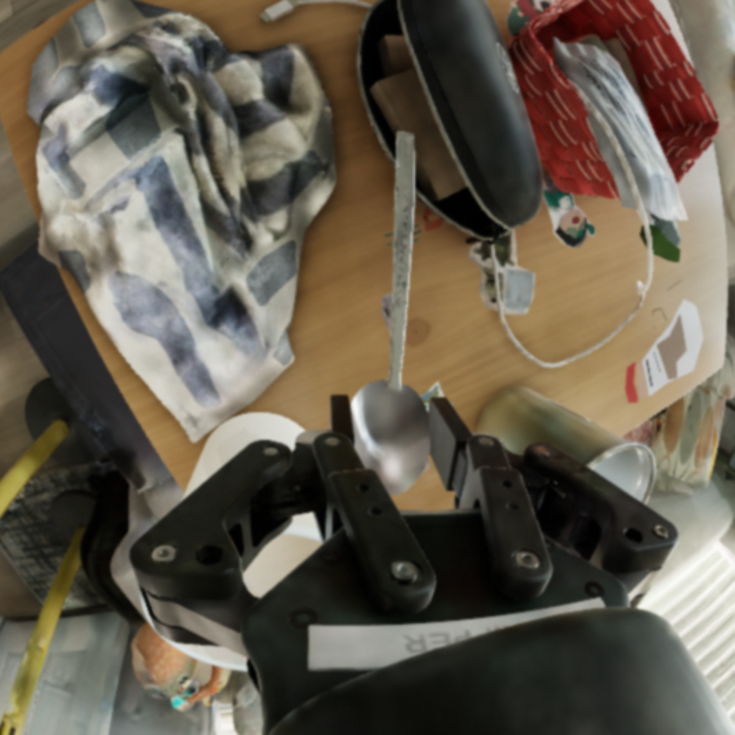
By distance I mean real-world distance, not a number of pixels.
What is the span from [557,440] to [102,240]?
295mm

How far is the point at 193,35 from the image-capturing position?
0.170 metres

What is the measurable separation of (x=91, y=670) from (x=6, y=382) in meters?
1.229

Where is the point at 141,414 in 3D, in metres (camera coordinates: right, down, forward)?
(-0.155, 0.031, 0.252)

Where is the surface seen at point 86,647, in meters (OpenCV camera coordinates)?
(-1.204, 1.232, 1.193)

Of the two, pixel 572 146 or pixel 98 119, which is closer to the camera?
pixel 98 119

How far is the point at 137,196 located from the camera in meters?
0.190

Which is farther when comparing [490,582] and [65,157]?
[65,157]

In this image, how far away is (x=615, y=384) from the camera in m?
0.343

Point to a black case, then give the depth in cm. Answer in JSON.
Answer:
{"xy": [455, 11], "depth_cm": 13.9}

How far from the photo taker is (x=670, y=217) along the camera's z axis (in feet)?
0.591

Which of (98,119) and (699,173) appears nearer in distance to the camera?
(98,119)

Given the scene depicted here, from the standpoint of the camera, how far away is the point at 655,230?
0.186m

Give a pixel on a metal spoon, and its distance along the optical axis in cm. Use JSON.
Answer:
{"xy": [378, 407], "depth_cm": 16.7}

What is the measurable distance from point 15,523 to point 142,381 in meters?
1.706

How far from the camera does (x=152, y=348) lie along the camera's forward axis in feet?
0.757

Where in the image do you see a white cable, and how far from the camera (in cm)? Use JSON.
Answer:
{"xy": [658, 247], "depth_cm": 19.1}

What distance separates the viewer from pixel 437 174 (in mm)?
210

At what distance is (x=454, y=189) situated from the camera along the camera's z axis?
21.6 centimetres

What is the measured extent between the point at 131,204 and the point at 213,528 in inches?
7.70
